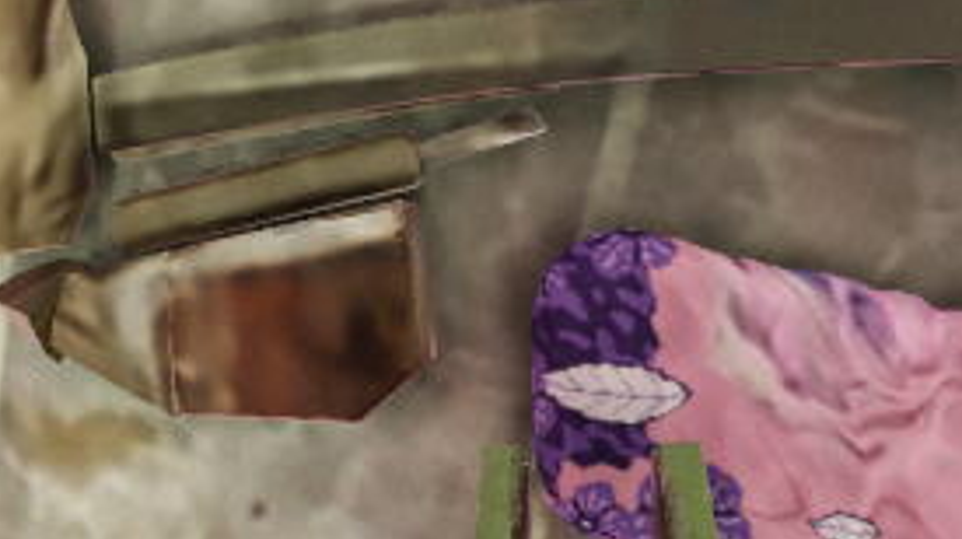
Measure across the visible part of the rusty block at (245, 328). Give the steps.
Physical span ≈ 3.7 cm
Edges: (226, 238), (265, 419)
Apparent span = √((265 − 226)² + (419 − 238)²) = 185 px
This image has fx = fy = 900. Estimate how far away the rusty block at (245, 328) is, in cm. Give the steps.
Distance from the camera = focal length × physical span ÷ apparent span = 900 × 3.7 ÷ 185 = 18.0 cm
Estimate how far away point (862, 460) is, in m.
0.174
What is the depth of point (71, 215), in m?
0.175
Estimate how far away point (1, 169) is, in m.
0.159
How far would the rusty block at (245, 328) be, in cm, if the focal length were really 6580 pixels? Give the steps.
Distance from the camera = focal length × physical span ÷ apparent span = 6580 × 3.7 ÷ 185 = 131.6 cm
